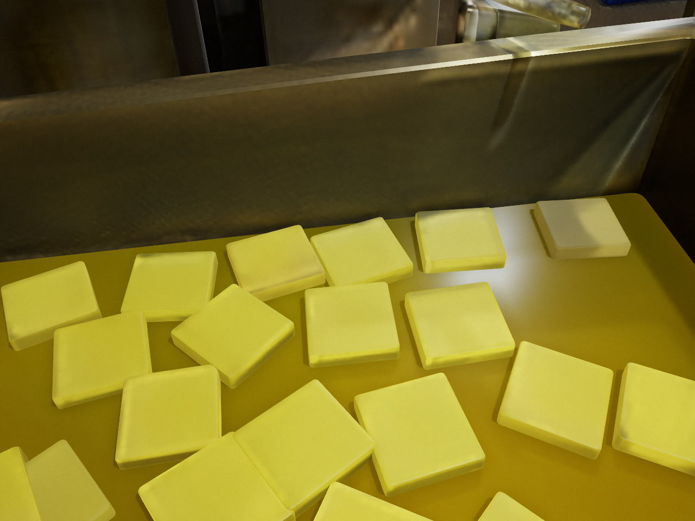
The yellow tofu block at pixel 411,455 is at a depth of 30.3 cm.
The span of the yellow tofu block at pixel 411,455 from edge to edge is 4.9 cm.
